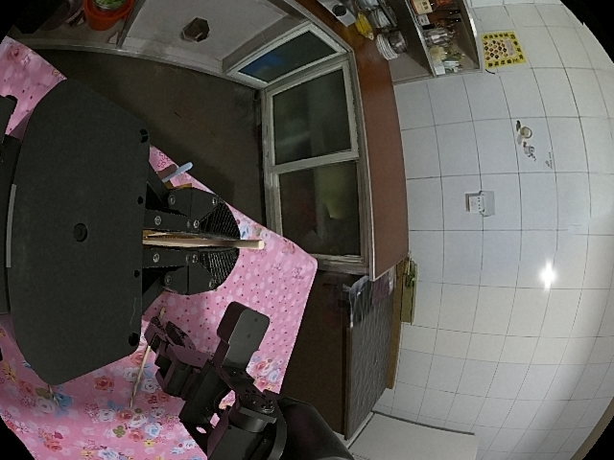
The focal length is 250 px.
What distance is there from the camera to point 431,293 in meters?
1.450

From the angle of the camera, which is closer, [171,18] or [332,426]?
[171,18]

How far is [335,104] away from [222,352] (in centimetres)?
116.3

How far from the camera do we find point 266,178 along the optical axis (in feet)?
4.689

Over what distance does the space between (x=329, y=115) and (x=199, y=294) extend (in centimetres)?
102.4

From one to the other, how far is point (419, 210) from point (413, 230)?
138mm

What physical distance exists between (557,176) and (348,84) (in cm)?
130.7

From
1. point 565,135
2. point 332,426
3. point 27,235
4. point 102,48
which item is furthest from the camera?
point 332,426

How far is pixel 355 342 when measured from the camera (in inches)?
43.87

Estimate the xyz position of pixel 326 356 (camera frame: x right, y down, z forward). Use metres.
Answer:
(0.105, 0.682, 1.205)

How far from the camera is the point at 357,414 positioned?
123.2cm

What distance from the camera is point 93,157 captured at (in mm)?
48

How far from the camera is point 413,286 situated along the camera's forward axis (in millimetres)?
1452

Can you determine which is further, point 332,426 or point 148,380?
point 332,426

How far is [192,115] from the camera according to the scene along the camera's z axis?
111.6 centimetres

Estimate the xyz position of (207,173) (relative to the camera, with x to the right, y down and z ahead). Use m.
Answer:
(-0.529, -0.299, 1.224)

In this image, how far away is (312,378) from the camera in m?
1.292

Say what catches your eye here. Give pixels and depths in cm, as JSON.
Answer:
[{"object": "narrow cupboard door", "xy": [270, 58], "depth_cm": 105.0}, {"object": "chopstick", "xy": [201, 242], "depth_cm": 20.6}]
